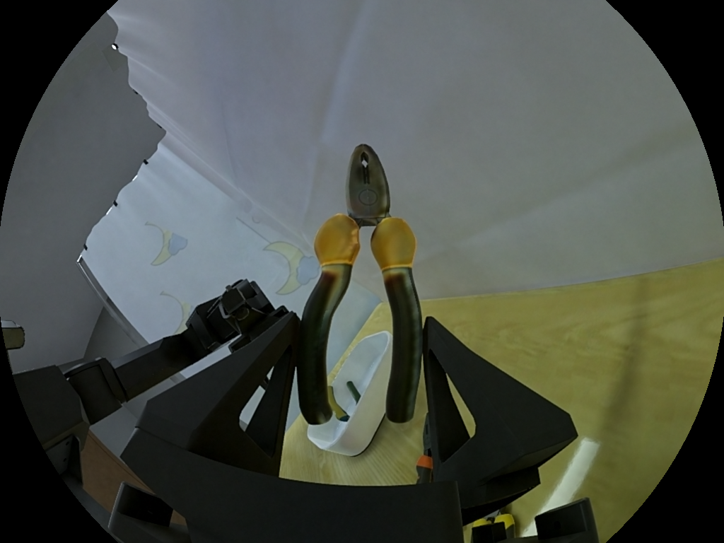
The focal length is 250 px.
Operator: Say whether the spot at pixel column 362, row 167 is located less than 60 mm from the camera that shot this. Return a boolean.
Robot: false
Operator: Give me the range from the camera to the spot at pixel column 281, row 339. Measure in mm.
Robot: 87 mm
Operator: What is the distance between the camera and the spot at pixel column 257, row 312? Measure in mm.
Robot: 308 mm
